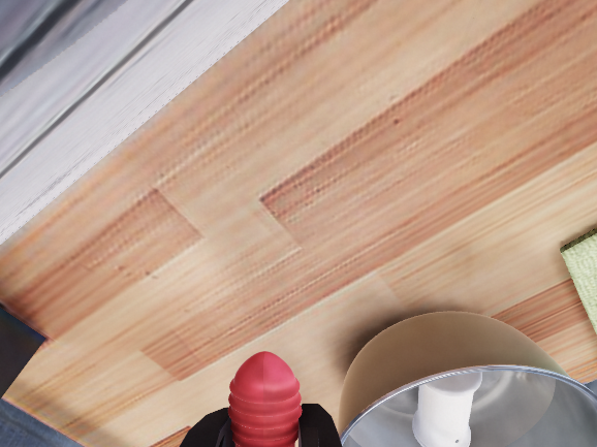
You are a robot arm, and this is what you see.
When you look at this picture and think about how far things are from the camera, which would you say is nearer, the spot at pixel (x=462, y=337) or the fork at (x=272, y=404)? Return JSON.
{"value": "fork at (x=272, y=404)"}
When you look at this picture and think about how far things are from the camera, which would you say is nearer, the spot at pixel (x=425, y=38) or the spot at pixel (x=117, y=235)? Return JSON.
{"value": "spot at pixel (x=425, y=38)"}
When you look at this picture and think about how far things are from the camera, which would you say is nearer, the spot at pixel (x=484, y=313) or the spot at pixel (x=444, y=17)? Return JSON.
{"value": "spot at pixel (x=444, y=17)"}
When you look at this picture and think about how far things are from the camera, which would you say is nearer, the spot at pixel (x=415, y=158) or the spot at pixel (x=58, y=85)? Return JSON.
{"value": "spot at pixel (x=58, y=85)"}
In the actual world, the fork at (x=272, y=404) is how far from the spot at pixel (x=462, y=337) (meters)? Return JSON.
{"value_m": 0.084}
